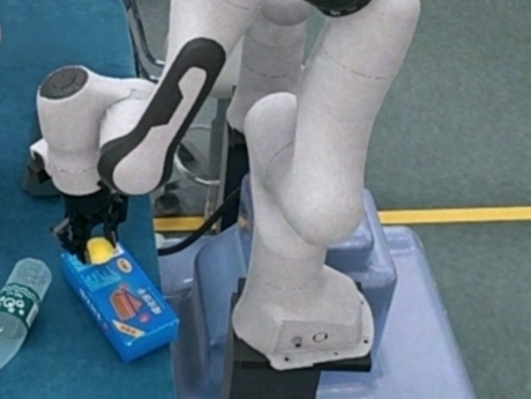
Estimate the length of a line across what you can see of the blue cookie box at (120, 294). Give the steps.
Real size ≈ 10.6 cm
Edges: (92, 315), (147, 276)
Size in the image = √((147 − 92)² + (315 − 276)²) = 67 px
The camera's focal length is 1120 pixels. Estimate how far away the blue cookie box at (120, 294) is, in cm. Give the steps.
Depth = focal length × real size / size in the image = 1120 × 10.6 / 67 = 177.2 cm
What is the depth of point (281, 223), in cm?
159.1
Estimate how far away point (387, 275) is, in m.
1.950
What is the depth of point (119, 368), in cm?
170.9
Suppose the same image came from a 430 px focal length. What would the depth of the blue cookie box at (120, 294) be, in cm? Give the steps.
Depth = focal length × real size / size in the image = 430 × 10.6 / 67 = 68.0 cm
